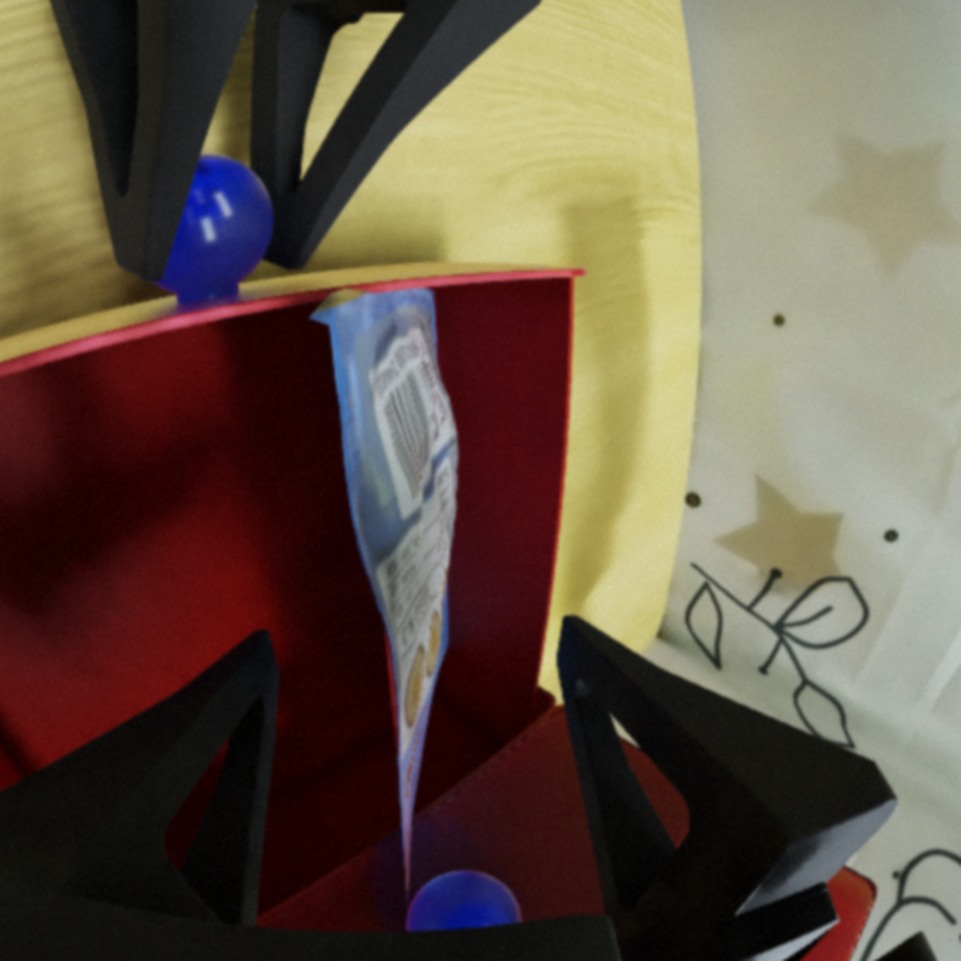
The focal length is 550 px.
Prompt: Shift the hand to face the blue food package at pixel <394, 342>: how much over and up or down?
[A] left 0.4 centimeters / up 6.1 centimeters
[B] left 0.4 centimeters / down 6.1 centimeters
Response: [A] left 0.4 centimeters / up 6.1 centimeters

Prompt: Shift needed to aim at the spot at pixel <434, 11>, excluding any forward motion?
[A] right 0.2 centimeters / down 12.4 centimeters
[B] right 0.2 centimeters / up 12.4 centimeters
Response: [B] right 0.2 centimeters / up 12.4 centimeters

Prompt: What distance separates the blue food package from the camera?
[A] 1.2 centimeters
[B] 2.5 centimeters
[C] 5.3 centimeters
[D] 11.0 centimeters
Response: [D] 11.0 centimeters

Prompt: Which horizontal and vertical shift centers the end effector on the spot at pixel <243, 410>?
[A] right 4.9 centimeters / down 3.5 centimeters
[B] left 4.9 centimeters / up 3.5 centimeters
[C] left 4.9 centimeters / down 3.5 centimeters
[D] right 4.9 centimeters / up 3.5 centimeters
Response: [B] left 4.9 centimeters / up 3.5 centimeters

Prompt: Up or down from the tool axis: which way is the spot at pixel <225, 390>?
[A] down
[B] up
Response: [B] up

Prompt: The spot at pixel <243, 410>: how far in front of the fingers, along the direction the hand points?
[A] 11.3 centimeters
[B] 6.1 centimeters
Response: [B] 6.1 centimeters

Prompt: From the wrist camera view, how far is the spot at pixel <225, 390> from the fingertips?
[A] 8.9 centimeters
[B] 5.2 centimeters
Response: [A] 8.9 centimeters

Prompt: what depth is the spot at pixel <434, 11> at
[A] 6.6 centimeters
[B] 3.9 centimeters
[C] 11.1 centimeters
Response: [A] 6.6 centimeters

